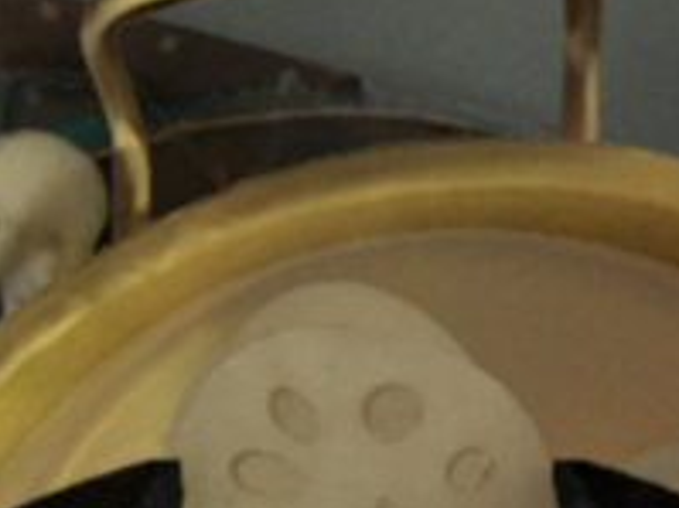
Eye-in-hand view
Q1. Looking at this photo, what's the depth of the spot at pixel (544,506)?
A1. about 18.6 centimeters

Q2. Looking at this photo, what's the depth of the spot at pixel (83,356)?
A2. about 23.7 centimeters

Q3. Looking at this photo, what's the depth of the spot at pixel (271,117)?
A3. about 30.6 centimeters

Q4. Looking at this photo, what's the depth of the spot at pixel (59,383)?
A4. about 24.2 centimeters

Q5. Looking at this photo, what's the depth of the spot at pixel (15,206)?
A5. about 29.5 centimeters

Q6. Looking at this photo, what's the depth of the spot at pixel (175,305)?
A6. about 25.1 centimeters

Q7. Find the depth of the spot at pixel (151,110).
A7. about 35.1 centimeters

